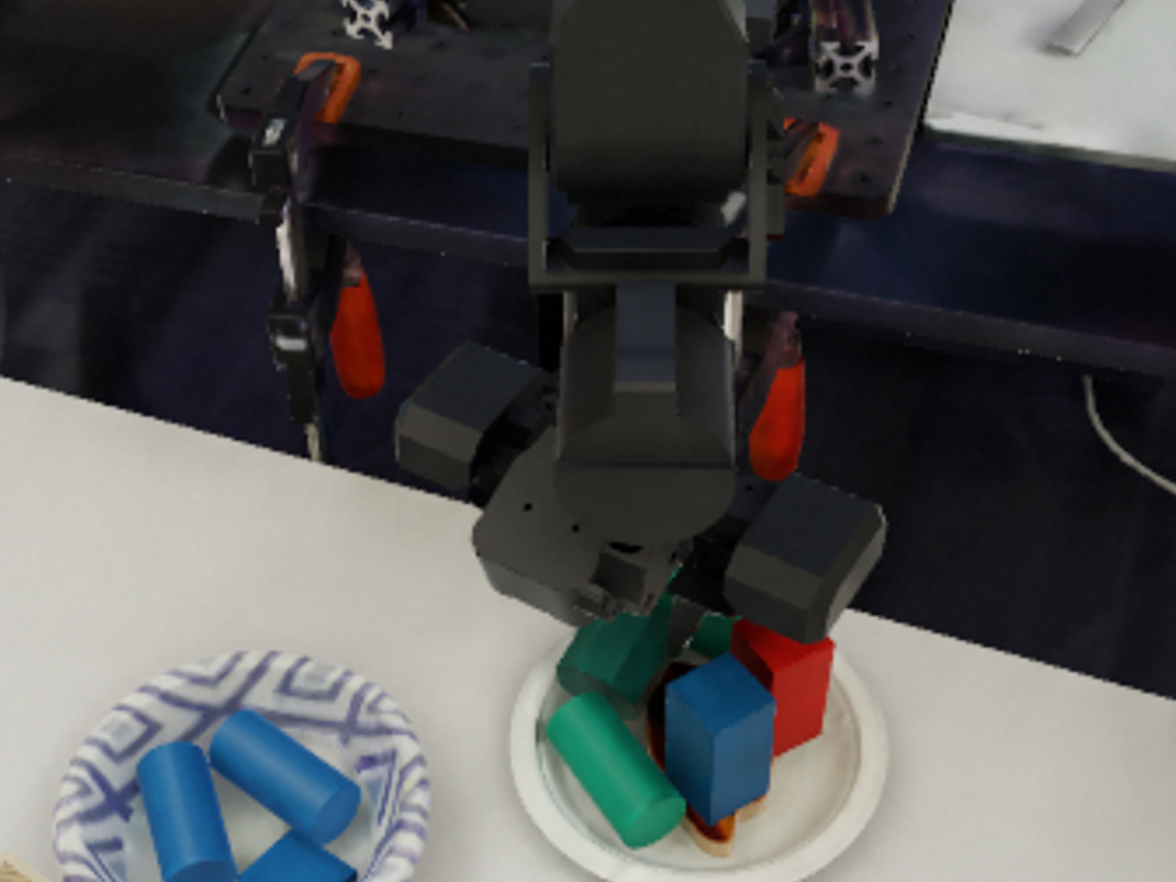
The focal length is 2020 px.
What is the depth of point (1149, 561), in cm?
184.0
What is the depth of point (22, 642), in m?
0.91
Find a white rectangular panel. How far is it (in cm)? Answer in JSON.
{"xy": [1114, 40], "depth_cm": 89.2}
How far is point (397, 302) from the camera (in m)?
2.16
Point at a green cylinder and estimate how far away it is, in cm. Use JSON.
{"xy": [631, 799], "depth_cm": 78.6}
